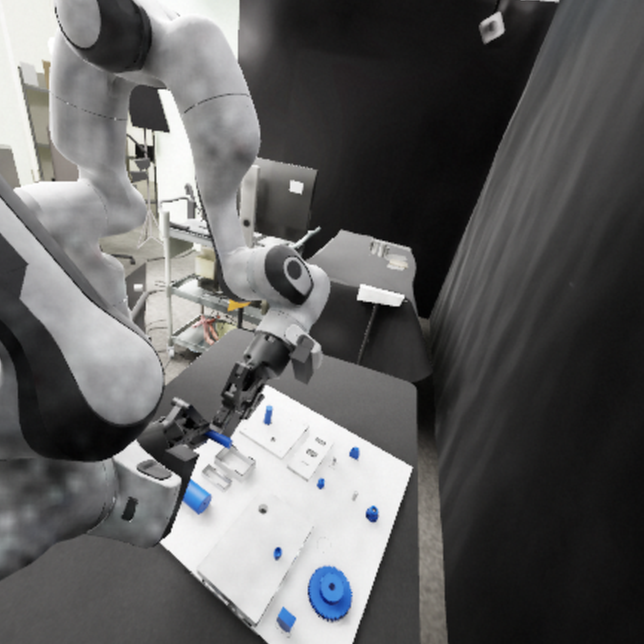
farther of the large blue gear near column 333, row 588 and the cart near column 203, row 332:
the cart
lens-to-point column 194, row 341 distance:
79.3 inches
the large blue gear near column 333, row 588 ↔ the cart near column 203, row 332 distance:
74.3 inches
point column 298, row 201 distance to camera:
58.2 inches
sensor-to-point column 124, row 429 distance:
8.1 inches
